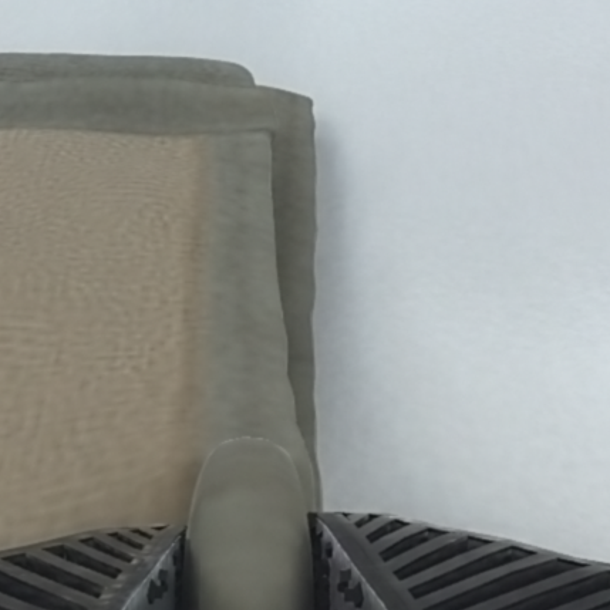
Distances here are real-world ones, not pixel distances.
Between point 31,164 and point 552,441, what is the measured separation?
0.101 m

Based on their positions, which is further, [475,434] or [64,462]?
[475,434]

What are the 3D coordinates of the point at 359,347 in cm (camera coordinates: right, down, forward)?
(1.0, 0.8, 17.5)

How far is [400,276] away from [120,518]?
103 mm

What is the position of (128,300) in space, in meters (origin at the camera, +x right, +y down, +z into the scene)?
(-0.024, -0.001, 0.130)

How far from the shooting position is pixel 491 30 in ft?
0.874

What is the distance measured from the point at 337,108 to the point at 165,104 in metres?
0.063

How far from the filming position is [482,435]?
16.1 centimetres

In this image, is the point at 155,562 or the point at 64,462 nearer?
the point at 155,562

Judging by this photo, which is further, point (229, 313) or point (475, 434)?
point (475, 434)

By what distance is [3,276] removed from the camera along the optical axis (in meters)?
0.131

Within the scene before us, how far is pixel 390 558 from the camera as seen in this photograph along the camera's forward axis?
0.070 metres

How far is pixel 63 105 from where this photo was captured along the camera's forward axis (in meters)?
0.180

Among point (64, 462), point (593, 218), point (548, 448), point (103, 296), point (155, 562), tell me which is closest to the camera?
point (155, 562)

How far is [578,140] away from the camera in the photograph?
227 millimetres

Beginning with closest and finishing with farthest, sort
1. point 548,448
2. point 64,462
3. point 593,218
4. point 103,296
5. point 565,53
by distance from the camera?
point 64,462
point 103,296
point 548,448
point 593,218
point 565,53

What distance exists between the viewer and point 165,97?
0.600ft

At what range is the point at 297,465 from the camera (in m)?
0.096

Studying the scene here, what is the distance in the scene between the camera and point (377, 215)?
0.203 m

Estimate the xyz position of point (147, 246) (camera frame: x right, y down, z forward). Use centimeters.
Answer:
(-2.4, -0.9, 14.1)

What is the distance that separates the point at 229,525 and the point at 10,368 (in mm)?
56

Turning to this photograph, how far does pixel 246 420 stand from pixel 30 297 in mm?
40

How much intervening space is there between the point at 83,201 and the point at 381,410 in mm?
61
